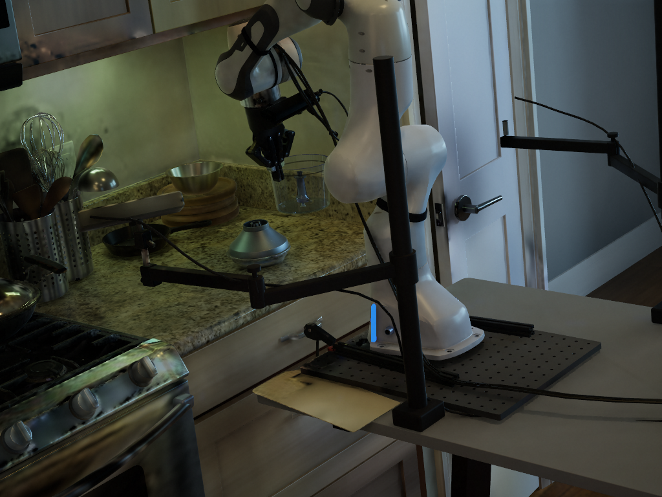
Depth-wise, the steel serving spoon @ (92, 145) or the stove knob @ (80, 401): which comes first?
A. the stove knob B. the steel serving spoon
A
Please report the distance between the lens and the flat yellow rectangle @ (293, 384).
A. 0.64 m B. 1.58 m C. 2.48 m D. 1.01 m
C
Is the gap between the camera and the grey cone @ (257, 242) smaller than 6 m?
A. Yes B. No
A
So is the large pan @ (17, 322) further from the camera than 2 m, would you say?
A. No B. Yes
B
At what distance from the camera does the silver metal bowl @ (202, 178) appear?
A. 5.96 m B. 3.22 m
B
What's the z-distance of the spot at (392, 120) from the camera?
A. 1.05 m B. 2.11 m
B
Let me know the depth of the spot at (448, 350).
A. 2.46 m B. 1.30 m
A
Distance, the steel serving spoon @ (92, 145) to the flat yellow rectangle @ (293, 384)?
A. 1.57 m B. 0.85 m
B
